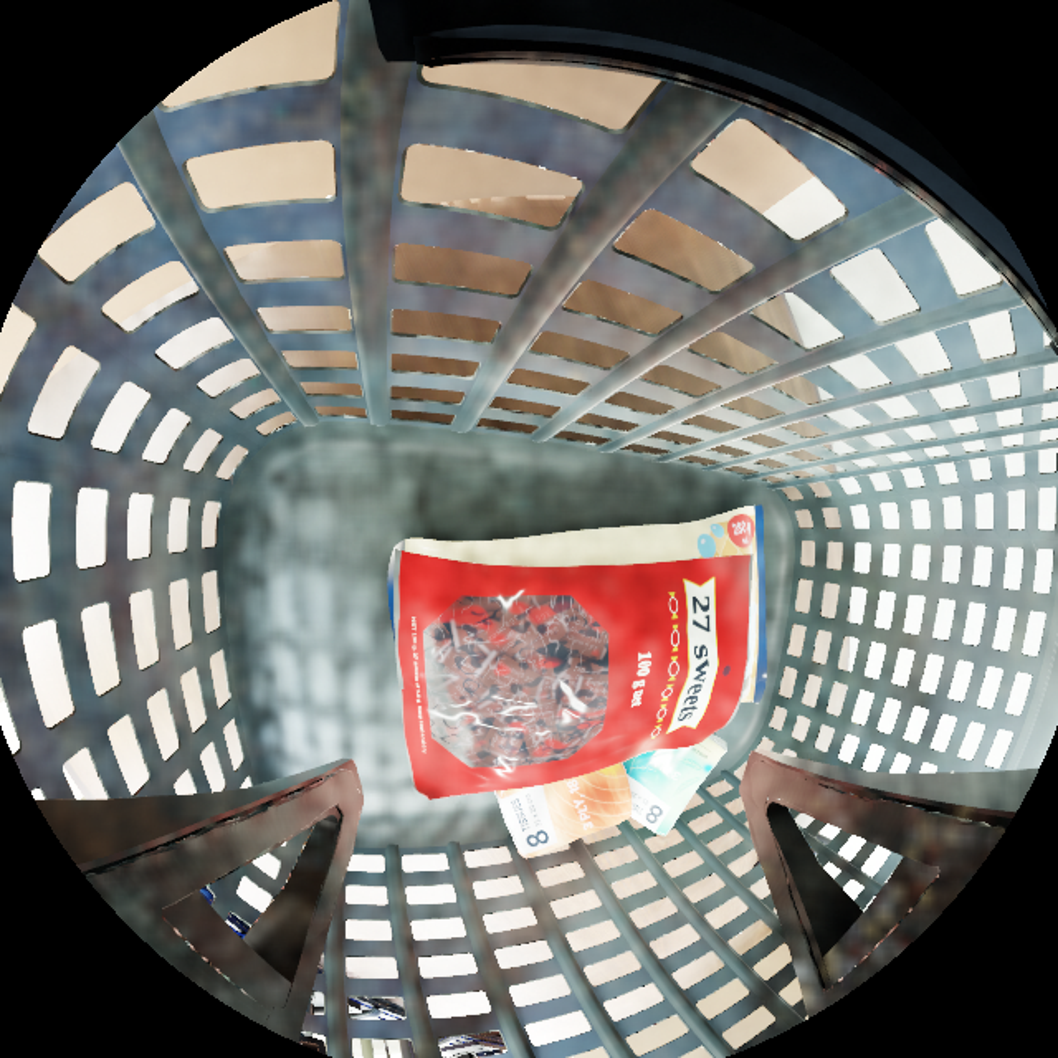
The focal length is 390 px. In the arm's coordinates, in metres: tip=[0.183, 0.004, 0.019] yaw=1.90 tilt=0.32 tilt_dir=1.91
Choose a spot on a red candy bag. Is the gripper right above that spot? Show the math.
Red candy bag: at (582, 663)
Where the gripper would land: (486, 679)
Offset right in the image ≈ 0.037 m
Offset up in the image ≈ 0.005 m
Image right, in the arm's axes = (cos(yaw), sin(yaw)) = (cos(1.90), sin(1.90)) = (-0.323, 0.946)
Image up, in the arm's axes = (-sin(yaw), cos(yaw)) = (-0.946, -0.323)
Move = offset right × image right + offset up × image up = 0.037 × (-0.323, 0.946) + 0.005 × (-0.946, -0.323) = (-0.017, 0.033) m
Target = tip + move = (0.183, 0.004) + (-0.017, 0.033) = (0.166, 0.037) m
Length of the move = √((-0.017)² + 0.033²) = 0.037 m
Lined up (within 0.02 m)? 0.037 ≥ 0.02, so no
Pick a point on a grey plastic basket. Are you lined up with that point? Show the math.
Grey plastic basket: at (331, 490)
Where the gripper would land: (486, 679)
Offset right in the image ≈ -0.063 m
Offset up in the image ≈ 0.075 m
Image right, in the arm's axes = (cos(yaw), sin(yaw)) = (cos(1.90), sin(1.90)) = (-0.323, 0.946)
Image up, in the arm's axes = (-sin(yaw), cos(yaw)) = (-0.946, -0.323)
Move = offset right × image right + offset up × image up = -0.063 × (-0.323, 0.946) + 0.075 × (-0.946, -0.323) = (-0.051, -0.084) m
Target = tip + move = (0.183, 0.004) + (-0.051, -0.084) = (0.132, -0.080) m
Length of the move = √((-0.051)² + (-0.084)²) = 0.098 m
Lined up (within 0.02 m)? 0.098 ≥ 0.02, so no
